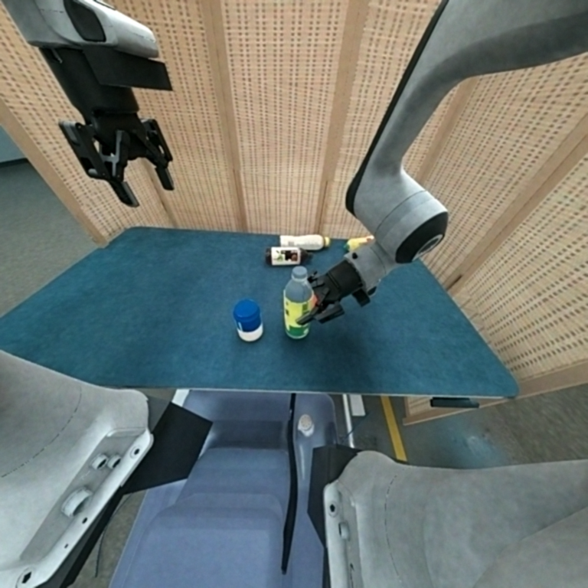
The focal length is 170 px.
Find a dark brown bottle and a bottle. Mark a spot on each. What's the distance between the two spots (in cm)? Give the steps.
Dark brown bottle: pixel (292, 256), depth ~ 68.4 cm
Bottle: pixel (295, 308), depth ~ 36.9 cm
Gap in the image plane ~ 17.8 cm
Depth gap = 68.4 - 36.9 = 31.5 cm
Straight-line distance = sqrt(gap in the image plane**2 + depth gap**2) = sqrt(17.8**2 + 31.5**2) = 36.2 cm
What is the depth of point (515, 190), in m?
0.600
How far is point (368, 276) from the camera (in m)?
0.352
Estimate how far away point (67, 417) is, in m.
0.219
